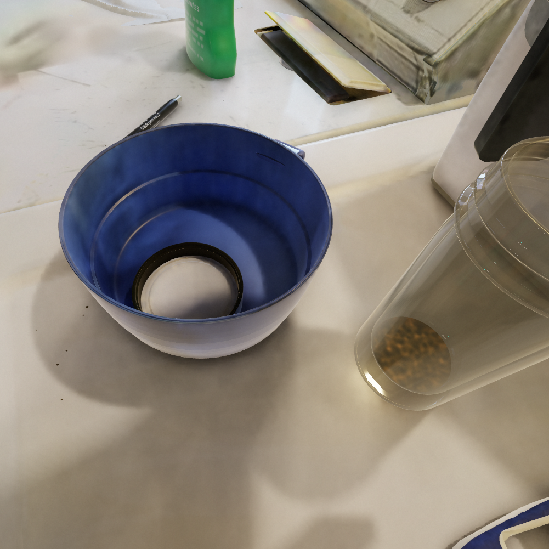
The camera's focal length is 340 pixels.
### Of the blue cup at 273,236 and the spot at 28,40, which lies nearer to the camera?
Pretty sure it's the blue cup at 273,236.

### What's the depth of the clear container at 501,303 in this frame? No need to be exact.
It's 8 cm away.

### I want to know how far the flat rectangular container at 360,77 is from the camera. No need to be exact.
Its depth is about 43 cm.

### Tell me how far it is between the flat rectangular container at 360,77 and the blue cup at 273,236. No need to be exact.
I'd say 35 cm.

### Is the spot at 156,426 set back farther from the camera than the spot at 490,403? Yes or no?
no

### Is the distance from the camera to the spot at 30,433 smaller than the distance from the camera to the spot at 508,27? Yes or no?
yes

